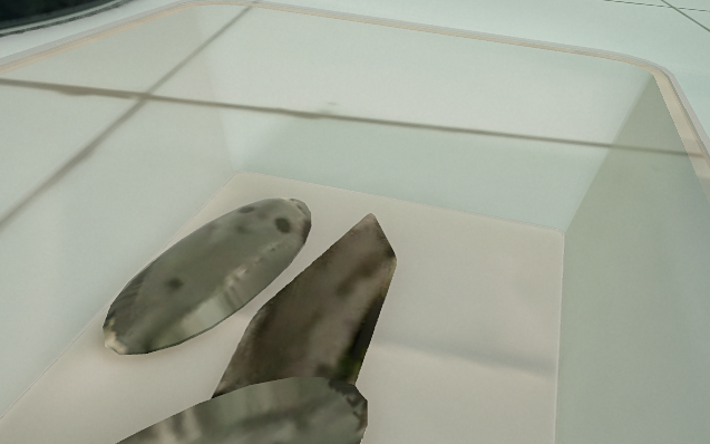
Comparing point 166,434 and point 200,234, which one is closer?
point 166,434

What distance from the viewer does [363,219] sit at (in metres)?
0.161

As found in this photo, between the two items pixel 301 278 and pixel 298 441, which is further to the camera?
pixel 301 278

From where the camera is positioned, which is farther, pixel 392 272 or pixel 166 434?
pixel 392 272

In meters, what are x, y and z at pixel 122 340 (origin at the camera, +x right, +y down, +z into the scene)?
(-0.047, 0.024, 0.119)

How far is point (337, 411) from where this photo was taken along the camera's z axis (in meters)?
0.103

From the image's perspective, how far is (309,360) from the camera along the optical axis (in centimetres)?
11.7

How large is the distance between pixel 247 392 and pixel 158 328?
0.099 feet

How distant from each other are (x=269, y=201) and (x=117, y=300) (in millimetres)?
50

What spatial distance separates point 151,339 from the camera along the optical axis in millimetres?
120

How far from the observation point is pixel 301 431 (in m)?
0.101

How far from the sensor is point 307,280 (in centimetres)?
13.8

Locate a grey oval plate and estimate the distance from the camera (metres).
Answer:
[208, 285], 0.131 metres

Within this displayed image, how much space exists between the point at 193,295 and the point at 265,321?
1.7 cm

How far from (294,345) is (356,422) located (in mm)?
25

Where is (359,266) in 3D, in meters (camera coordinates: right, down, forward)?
(0.001, 0.011, 0.144)

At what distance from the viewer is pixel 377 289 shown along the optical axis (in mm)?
137

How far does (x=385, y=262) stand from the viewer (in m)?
0.146
